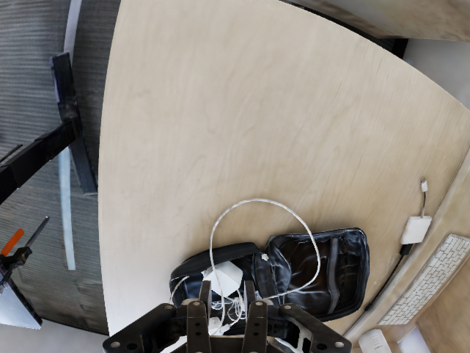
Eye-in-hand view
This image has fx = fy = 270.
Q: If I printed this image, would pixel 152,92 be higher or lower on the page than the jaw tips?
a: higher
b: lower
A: a
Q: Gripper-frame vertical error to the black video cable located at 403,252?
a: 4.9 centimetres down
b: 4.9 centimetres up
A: a
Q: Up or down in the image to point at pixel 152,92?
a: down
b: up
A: b
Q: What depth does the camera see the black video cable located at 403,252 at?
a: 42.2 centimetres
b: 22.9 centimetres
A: a
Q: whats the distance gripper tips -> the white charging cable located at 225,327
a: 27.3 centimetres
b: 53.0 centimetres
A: a
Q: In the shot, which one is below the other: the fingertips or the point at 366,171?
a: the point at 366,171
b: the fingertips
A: b
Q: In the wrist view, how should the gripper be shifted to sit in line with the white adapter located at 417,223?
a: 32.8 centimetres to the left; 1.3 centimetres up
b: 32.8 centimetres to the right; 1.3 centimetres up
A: b
